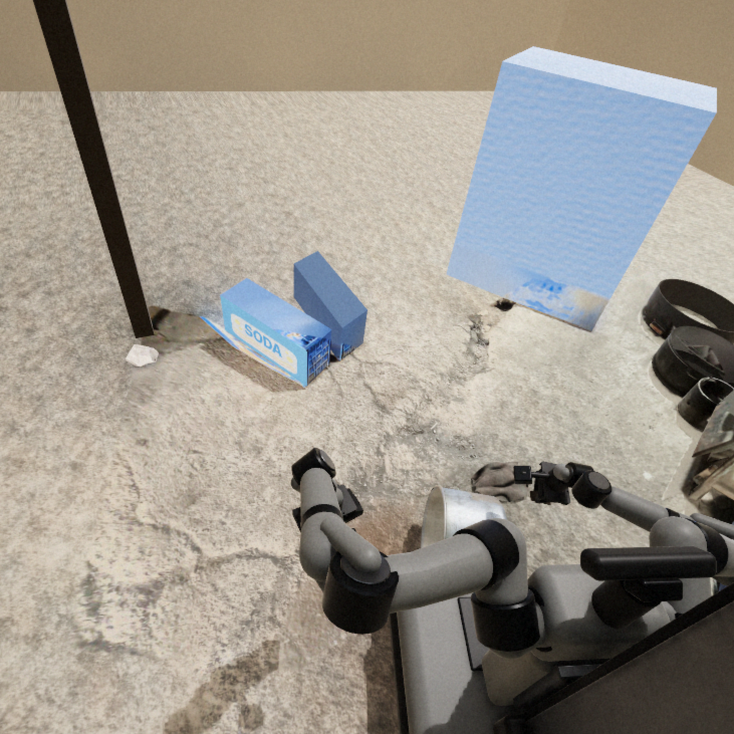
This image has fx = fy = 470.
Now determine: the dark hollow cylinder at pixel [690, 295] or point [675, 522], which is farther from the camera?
the dark hollow cylinder at pixel [690, 295]

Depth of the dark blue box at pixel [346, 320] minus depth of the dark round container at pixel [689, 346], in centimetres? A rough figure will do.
-33 cm

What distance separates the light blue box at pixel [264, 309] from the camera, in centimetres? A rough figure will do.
182 cm

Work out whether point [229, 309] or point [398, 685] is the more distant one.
point [229, 309]

